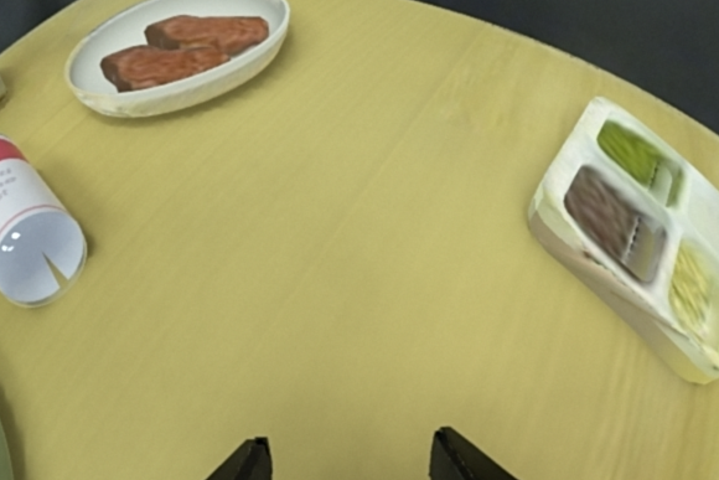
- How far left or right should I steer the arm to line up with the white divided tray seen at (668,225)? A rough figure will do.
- 0.21 m right
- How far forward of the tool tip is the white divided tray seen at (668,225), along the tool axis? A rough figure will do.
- Approx. 0.13 m
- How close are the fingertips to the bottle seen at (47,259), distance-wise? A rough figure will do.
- Approx. 0.19 m
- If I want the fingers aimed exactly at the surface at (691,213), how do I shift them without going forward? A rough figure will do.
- 0.25 m right, then 0.03 m up
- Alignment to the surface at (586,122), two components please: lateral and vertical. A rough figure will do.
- 0.18 m right, then 0.08 m up
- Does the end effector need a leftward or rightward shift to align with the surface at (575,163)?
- Right
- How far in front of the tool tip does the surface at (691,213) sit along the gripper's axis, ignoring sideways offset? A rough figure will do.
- Approx. 0.16 m
